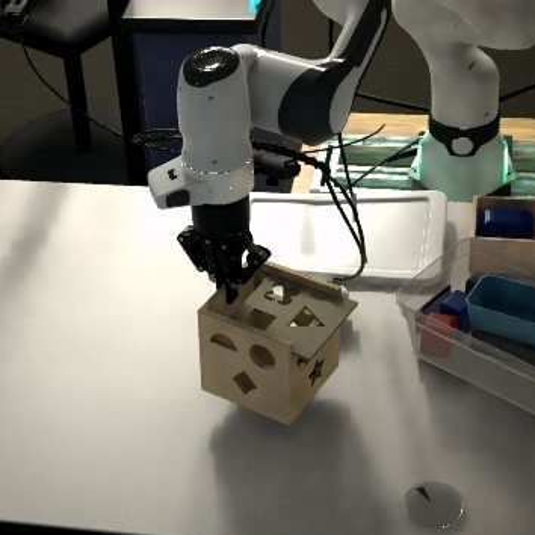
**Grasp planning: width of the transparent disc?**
Something like 0.07 m.

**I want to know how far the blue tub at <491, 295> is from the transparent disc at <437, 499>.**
It comes to 0.36 m.

